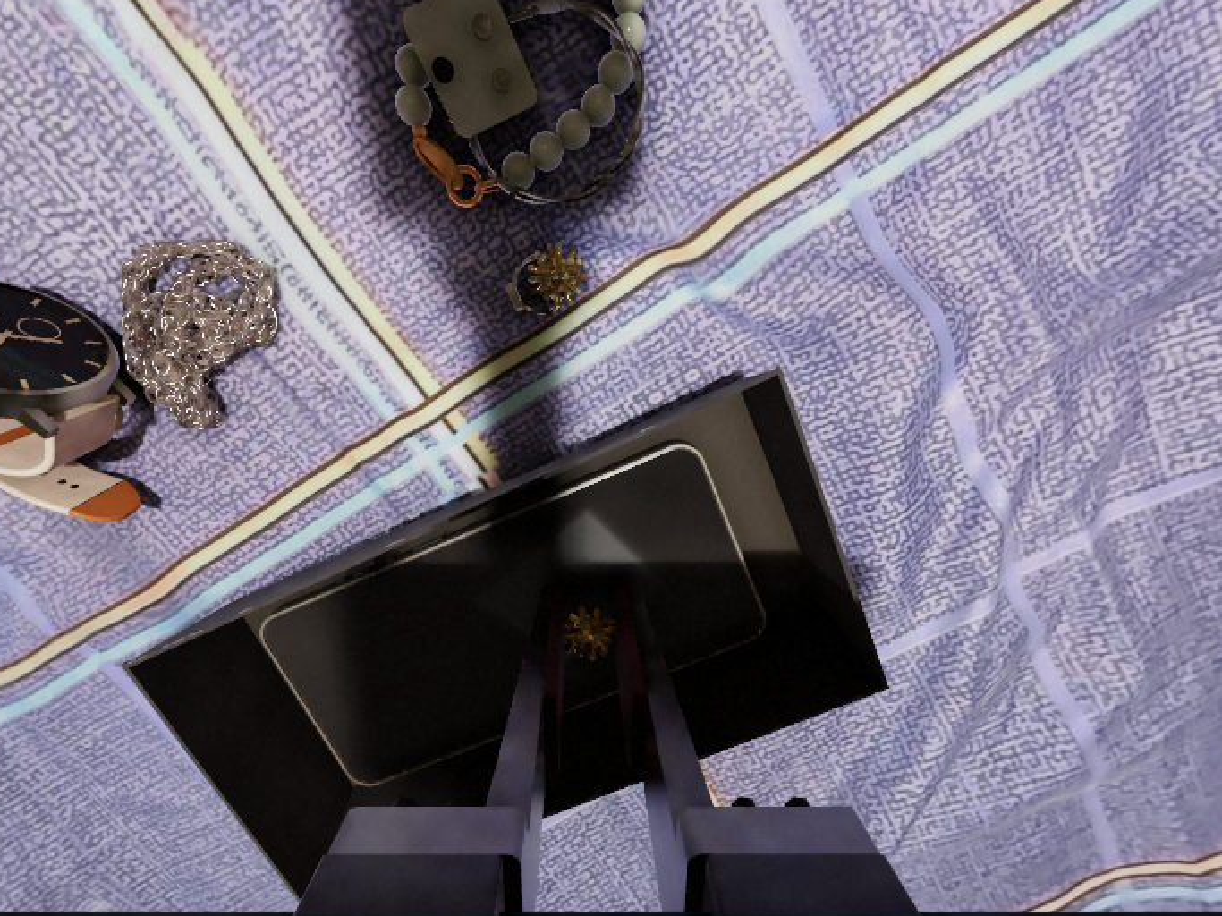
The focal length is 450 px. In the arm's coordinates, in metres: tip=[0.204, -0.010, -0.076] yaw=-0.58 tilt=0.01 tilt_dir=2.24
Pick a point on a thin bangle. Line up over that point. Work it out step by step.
Thin bangle: pixel (541, 4)
Going straight down, the gripper lands at: (589, 593)
Offset right in the image ≈ -0.014 m
Offset up in the image ≈ 0.171 m
Image right, in the arm's axes = (cos(yaw), sin(yaw)) = (cos(-0.58), sin(-0.58)) = (0.836, -0.548)
Image up, in the arm's axes = (-sin(yaw), cos(yaw)) = (0.548, 0.836)
Move = offset right × image right + offset up × image up = -0.014 × (0.836, -0.548) + 0.171 × (0.548, 0.836) = (0.082, 0.151) m
New position = tip + move = (0.204, -0.010) + (0.082, 0.151) = (0.286, 0.141) m
Length of the move = √(0.082² + 0.151²) = 0.172 m
Already lined up (within 0.02 m)? 0.172 ≥ 0.02, so no
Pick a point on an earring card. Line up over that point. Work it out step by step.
Earring card: pixel (466, 61)
Going straight down, the gripper lands at: (589, 593)
Offset right in the image ≈ -0.034 m
Offset up in the image ≈ 0.156 m
Image right, in the arm's axes = (cos(yaw), sin(yaw)) = (cos(-0.58), sin(-0.58)) = (0.836, -0.548)
Image up, in the arm's axes = (-sin(yaw), cos(yaw)) = (0.548, 0.836)
Move = offset right × image right + offset up × image up = -0.034 × (0.836, -0.548) + 0.156 × (0.548, 0.836) = (0.057, 0.149) m
New position = tip + move = (0.204, -0.010) + (0.057, 0.149) = (0.261, 0.139) m
Length of the move = √(0.057² + 0.149²) = 0.160 m
Already lined up (within 0.02 m)? 0.160 ≥ 0.02, so no
